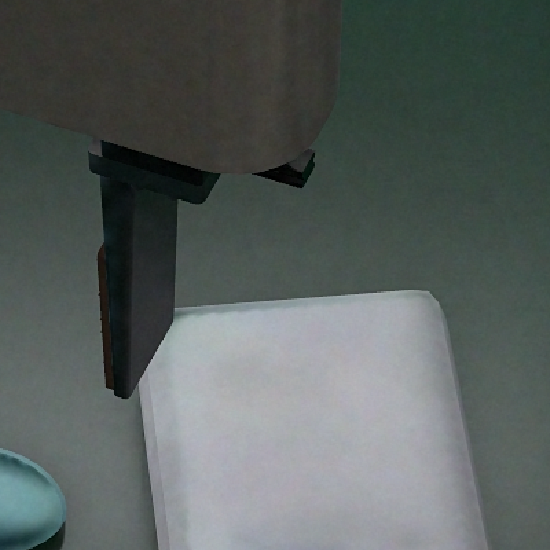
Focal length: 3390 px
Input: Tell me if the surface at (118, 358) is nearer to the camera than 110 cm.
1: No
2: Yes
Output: 2
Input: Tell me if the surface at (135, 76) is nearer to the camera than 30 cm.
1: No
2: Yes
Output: 1
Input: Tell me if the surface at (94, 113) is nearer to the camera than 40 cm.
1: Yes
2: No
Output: 2
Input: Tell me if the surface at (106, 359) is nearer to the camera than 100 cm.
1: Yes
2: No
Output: 1
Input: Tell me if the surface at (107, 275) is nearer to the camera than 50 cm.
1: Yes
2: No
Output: 2
